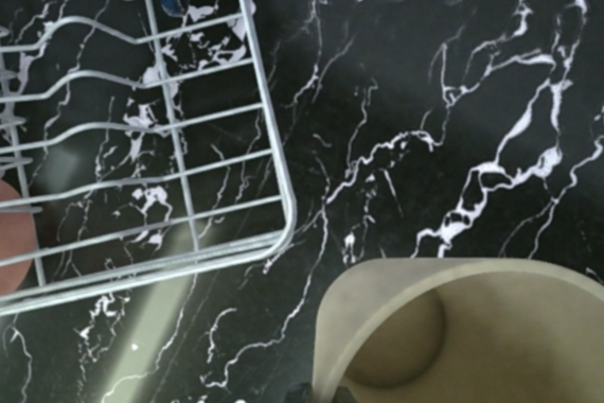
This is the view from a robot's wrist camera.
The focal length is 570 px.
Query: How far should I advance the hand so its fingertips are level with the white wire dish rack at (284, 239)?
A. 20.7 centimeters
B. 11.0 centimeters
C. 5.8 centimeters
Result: B. 11.0 centimeters
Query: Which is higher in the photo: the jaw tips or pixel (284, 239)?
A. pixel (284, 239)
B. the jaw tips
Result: A. pixel (284, 239)
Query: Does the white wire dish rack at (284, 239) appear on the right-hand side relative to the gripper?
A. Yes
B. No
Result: B. No
